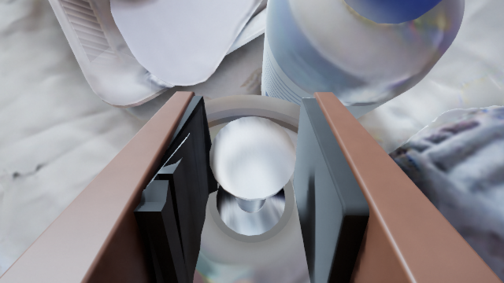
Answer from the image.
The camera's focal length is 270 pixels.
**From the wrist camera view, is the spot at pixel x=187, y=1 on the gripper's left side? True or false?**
True

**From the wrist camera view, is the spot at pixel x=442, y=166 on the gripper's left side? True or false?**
False

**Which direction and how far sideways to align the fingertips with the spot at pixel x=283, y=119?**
Right by 0.009 metres

